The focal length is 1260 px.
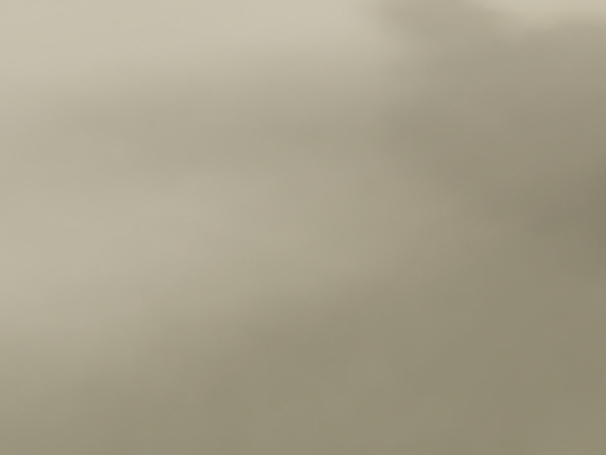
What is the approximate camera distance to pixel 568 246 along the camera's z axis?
315 mm

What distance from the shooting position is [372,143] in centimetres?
39.3

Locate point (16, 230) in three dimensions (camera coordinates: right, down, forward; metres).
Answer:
(-0.080, 0.001, 0.360)

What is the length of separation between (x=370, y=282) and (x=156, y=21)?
27.5 centimetres

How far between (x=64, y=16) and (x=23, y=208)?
220 mm

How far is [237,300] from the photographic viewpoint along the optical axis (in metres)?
0.309

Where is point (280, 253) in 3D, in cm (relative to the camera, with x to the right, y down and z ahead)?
(-0.6, 0.7, 32.9)

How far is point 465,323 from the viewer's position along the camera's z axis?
0.942ft

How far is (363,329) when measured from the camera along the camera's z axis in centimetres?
28.9

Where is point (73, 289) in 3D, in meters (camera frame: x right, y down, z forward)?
(-0.058, 0.015, 0.324)

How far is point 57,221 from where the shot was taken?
0.363 meters

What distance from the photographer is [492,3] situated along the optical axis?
1.722ft

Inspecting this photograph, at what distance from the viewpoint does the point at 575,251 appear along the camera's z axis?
31.3 centimetres

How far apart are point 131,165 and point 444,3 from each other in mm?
193

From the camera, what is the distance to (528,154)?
37.2 cm
